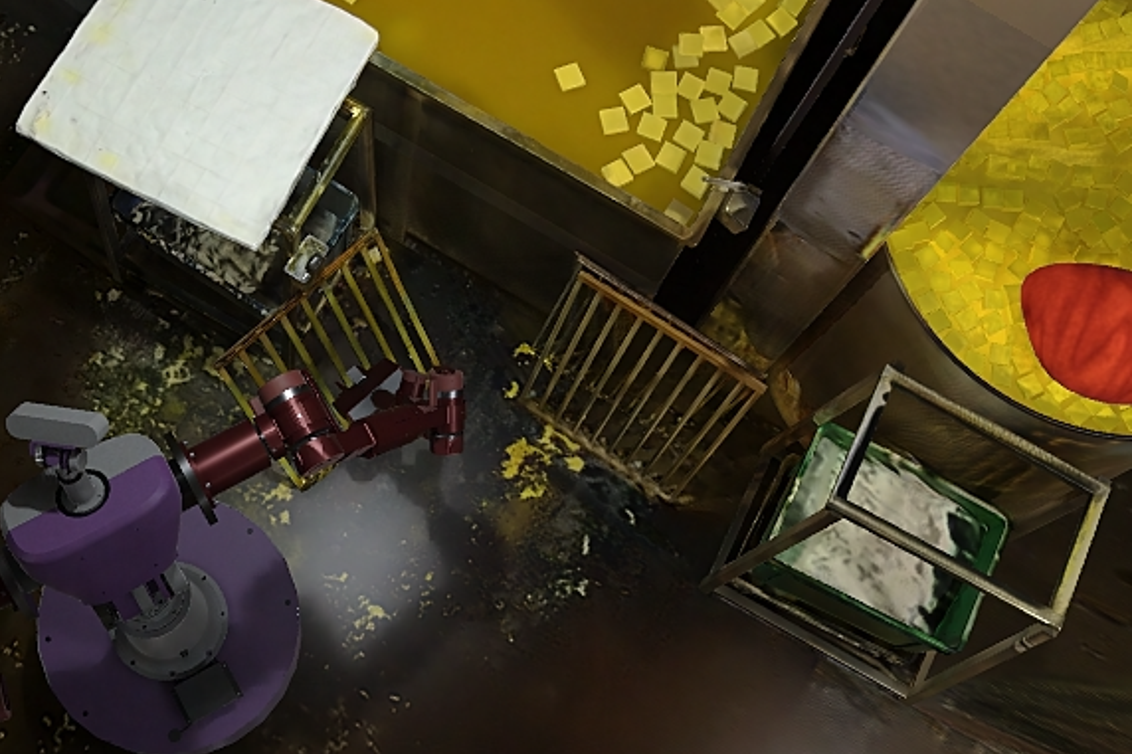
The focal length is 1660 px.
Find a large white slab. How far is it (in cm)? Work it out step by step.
Location: (173, 54)
Edges: (81, 21), (318, 143)
Size in the image = sqrt((318 - 81)^2 + (143 - 21)^2) = 267 px
Actual size: about 52.0 cm
Depth = focal length * actual size / size in the image = 1660 * 52.0 / 267 = 323.3 cm
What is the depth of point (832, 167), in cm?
304.2
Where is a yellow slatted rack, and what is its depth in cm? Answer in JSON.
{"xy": [278, 363], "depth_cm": 363.1}
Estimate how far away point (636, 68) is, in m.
3.501
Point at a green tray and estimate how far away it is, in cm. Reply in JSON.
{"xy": [883, 626], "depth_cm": 371.9}
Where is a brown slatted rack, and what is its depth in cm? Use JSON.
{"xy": [703, 351], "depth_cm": 357.8}
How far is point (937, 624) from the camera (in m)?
3.786
